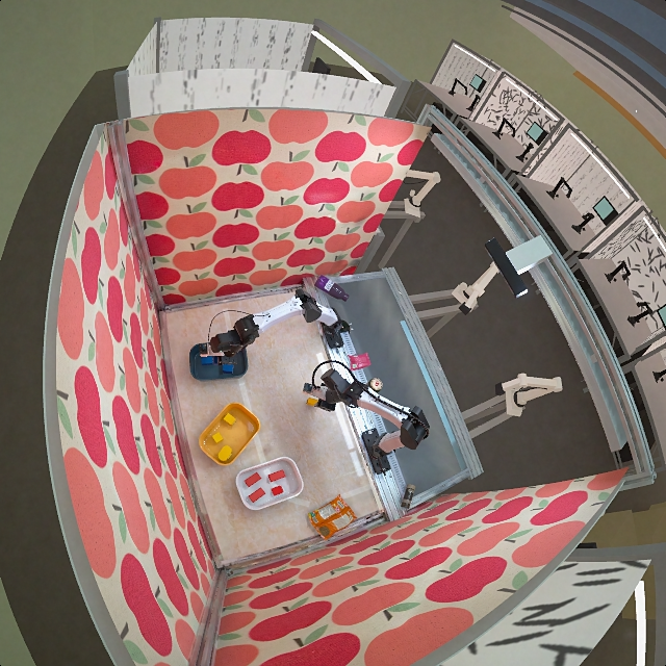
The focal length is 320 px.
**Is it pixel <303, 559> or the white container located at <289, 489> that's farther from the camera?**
The white container located at <289, 489>.

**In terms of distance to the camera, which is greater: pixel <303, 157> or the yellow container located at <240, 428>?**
The yellow container located at <240, 428>.

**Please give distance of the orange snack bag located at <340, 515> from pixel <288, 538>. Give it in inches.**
9.0 inches.

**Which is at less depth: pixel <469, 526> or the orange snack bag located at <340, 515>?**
Pixel <469, 526>.

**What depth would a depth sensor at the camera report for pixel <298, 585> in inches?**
29.2 inches.

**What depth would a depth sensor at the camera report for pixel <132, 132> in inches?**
25.7 inches.

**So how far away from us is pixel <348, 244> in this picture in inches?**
59.7 inches.

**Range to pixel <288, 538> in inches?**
42.9 inches.

